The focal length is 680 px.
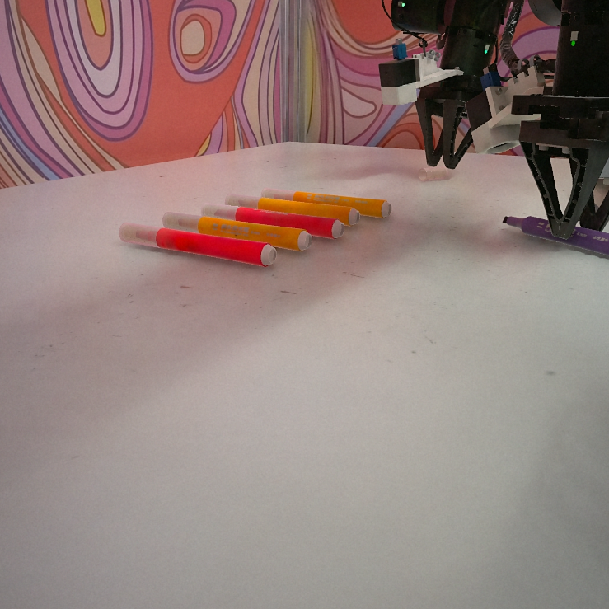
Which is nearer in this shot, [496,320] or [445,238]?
[496,320]

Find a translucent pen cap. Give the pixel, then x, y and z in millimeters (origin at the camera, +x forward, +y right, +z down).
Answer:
(144,233), at (505, -118, -52)

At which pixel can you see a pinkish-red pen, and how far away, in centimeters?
[214, 247], 47.4 centimeters

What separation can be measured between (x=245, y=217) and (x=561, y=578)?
43.1cm

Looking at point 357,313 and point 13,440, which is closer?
point 13,440

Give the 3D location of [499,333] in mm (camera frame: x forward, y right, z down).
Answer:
(350, 100, 15)

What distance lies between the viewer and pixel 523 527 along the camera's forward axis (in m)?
0.202

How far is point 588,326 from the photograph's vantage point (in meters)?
0.359

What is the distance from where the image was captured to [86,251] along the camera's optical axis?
500 millimetres

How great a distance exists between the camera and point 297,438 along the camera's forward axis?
0.820 ft

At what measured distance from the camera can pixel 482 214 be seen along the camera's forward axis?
63.5 cm

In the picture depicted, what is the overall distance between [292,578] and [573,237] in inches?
16.02

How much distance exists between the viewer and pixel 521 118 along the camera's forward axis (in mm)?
543

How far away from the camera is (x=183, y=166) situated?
0.929 m

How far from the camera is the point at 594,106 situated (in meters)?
0.440

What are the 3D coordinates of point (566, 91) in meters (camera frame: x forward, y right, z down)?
(0.471, 0.181, -0.147)

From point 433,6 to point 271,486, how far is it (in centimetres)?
71.7

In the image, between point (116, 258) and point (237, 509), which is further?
point (116, 258)

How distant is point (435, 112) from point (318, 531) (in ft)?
2.320
